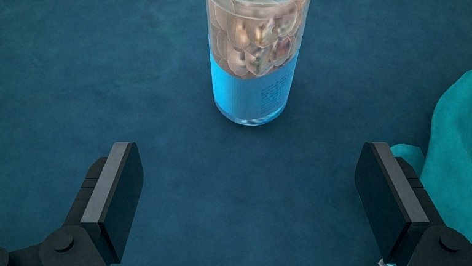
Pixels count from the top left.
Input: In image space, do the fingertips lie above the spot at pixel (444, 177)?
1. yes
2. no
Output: 1
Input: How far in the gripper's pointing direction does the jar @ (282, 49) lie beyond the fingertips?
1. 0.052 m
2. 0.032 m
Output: 1
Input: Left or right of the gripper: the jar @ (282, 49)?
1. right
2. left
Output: 1
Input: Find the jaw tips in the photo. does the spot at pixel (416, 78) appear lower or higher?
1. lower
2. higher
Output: 2
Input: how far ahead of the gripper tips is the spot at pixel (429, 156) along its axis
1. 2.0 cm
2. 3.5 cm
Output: 2
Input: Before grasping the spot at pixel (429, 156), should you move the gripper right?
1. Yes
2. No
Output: 1
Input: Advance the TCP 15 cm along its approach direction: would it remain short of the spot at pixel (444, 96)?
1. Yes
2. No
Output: 2
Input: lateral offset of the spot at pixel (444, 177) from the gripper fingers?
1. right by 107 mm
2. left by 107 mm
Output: 1
